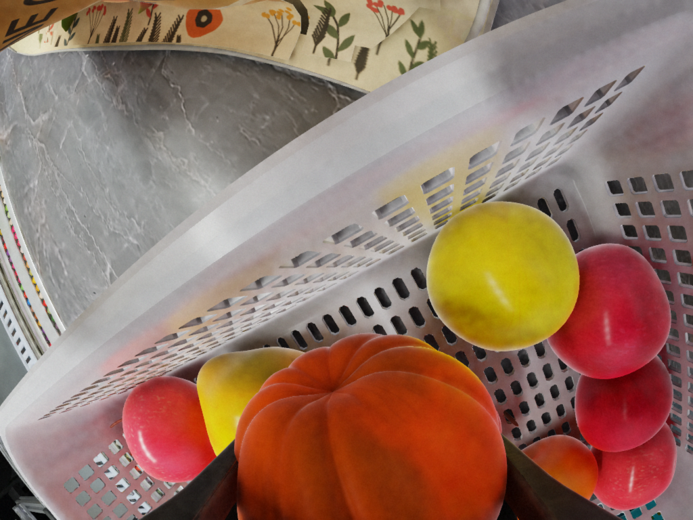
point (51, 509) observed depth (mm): 105
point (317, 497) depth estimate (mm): 50
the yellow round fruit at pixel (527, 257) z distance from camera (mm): 90
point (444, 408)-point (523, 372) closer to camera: point (444, 408)
